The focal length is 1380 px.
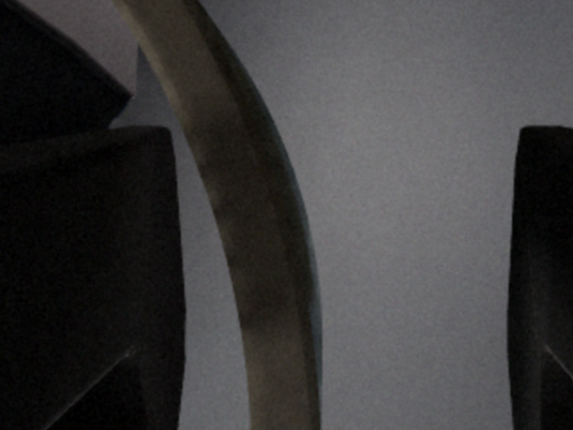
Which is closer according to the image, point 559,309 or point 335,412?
point 559,309

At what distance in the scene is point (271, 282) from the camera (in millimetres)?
65

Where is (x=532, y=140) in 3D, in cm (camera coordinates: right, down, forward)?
(1.2, -0.4, 6.7)

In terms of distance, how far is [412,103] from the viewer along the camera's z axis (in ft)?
0.502

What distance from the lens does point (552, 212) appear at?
60 millimetres

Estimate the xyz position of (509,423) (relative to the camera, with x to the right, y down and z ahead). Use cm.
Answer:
(2.7, 2.6, 16.9)

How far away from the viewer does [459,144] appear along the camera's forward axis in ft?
0.509

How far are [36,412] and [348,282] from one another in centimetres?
11.2

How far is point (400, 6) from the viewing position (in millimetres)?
149

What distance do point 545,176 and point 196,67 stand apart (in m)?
0.017

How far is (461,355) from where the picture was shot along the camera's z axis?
0.165 metres

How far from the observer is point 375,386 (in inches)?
6.51

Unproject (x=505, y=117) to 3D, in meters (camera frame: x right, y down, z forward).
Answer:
(0.025, -0.011, 0.155)

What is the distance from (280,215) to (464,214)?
96 millimetres

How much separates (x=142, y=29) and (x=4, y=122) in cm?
2.7

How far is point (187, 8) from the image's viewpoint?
65 millimetres

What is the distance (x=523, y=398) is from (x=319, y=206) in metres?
0.085

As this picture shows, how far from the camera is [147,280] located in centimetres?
6.8

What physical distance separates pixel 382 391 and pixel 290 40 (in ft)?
0.147
